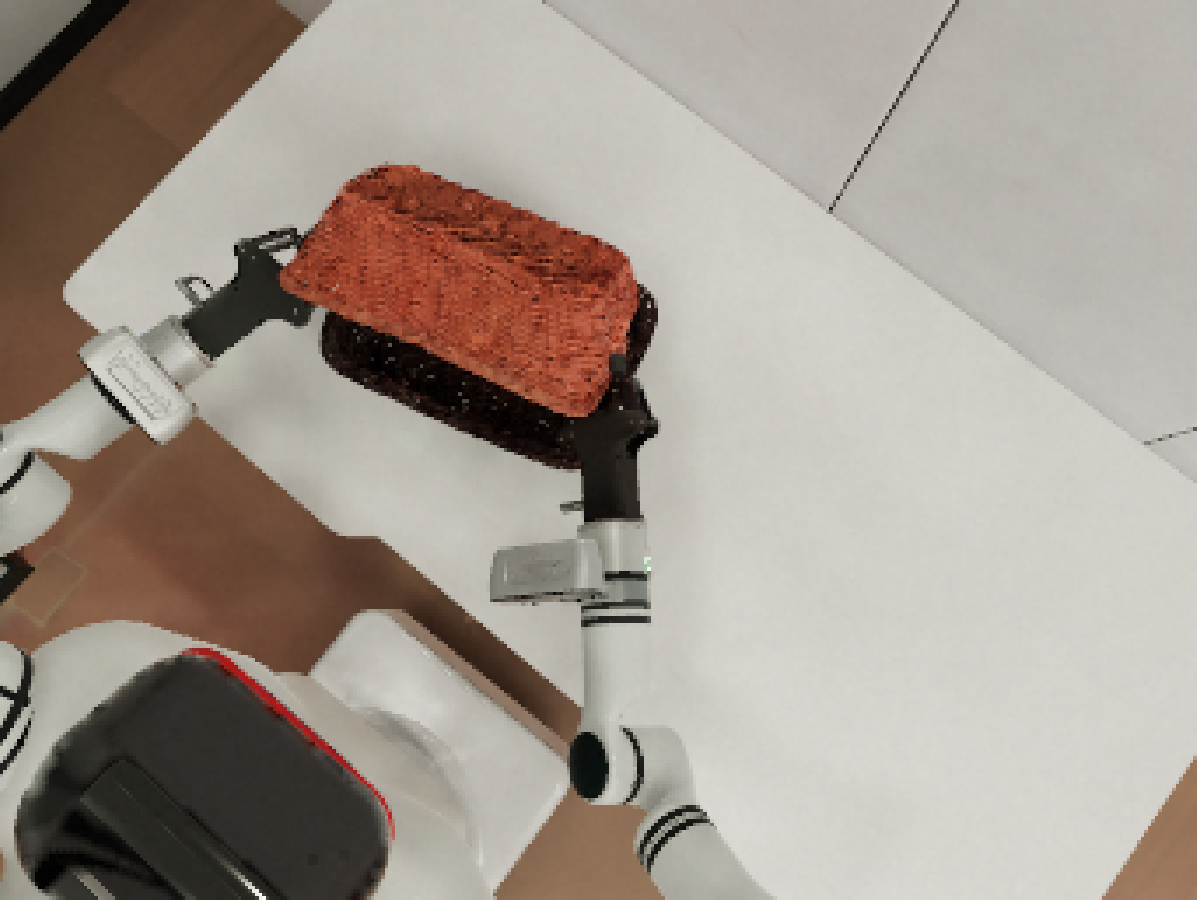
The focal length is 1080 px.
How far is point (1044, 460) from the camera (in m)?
1.113
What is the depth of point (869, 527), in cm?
109.9
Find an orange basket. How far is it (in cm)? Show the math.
Location: (348, 243)
Opposite edges: (322, 211), (625, 346)
Size in the image = sqrt((625 - 322)**2 + (346 - 211)**2) = 332 px
Actual size ~ 29.2 cm
Distance from the camera = focal length * actual size / size in the image = 1080 * 29.2 / 332 = 95.0 cm
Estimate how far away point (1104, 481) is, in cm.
110.8
